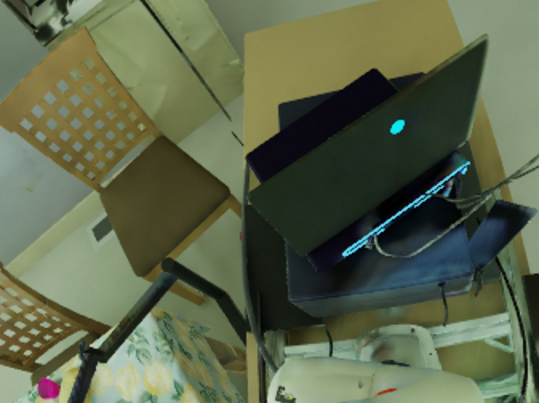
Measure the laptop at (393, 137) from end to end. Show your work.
Actual size ≈ 36.9 cm
Edge pixels: (269, 223), (482, 77)
Apparent size = sqrt((482 - 269)^2 + (223 - 77)^2) = 258 px
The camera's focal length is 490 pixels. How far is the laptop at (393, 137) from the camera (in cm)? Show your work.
Depth = focal length * actual size / apparent size = 490 * 36.9 / 258 = 70.1 cm
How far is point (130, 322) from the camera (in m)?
0.873
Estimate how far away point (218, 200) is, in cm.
154.1
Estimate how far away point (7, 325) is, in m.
1.258
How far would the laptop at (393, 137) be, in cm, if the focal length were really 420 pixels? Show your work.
Depth = focal length * actual size / apparent size = 420 * 36.9 / 258 = 60.1 cm
